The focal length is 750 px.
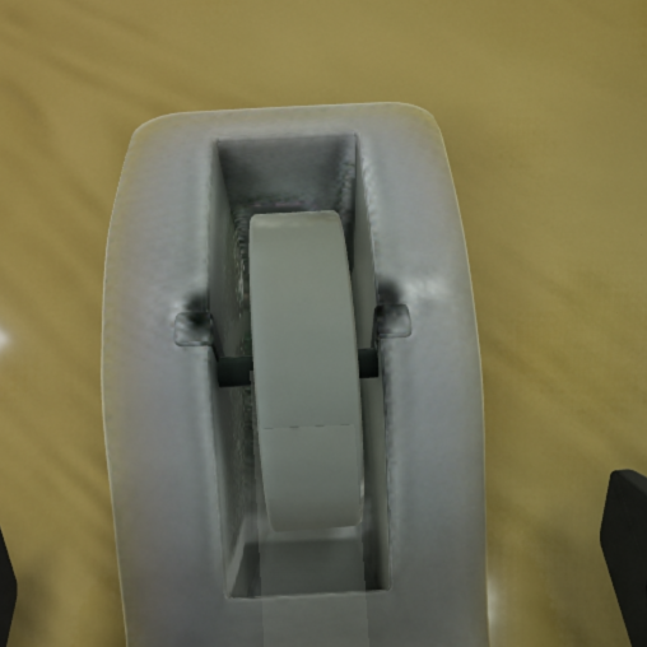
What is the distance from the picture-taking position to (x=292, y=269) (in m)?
0.090

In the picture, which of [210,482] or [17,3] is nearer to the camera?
[210,482]

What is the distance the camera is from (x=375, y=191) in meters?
0.110

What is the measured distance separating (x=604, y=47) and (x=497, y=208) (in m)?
0.059

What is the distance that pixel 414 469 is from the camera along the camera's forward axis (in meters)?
0.104

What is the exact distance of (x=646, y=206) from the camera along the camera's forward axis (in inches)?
6.61

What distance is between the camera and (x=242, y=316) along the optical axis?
0.145 metres

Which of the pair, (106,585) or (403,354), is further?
(106,585)

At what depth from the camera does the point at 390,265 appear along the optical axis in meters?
0.104

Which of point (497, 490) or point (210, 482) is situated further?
point (497, 490)

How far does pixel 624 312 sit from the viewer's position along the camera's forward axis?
0.157m

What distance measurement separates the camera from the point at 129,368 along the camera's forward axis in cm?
9.9

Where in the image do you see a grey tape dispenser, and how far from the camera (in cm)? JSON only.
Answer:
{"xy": [252, 575], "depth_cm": 12.8}

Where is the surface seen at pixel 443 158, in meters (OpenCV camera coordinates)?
(0.019, -0.026, 0.116)

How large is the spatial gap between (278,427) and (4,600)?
55mm

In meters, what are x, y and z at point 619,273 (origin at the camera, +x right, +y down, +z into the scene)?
(0.064, -0.011, 0.161)

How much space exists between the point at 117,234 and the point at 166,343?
18mm

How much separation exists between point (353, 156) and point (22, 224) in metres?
0.084
